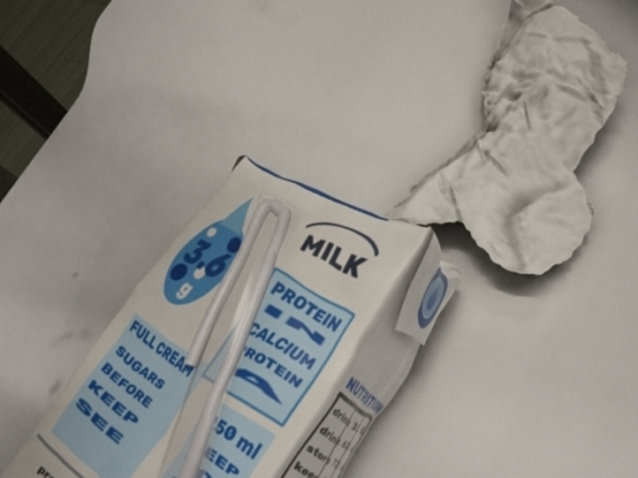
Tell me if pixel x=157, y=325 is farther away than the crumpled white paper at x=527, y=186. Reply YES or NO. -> NO
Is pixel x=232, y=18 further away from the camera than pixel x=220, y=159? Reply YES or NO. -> YES
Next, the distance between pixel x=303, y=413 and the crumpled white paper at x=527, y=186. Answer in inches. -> 3.9
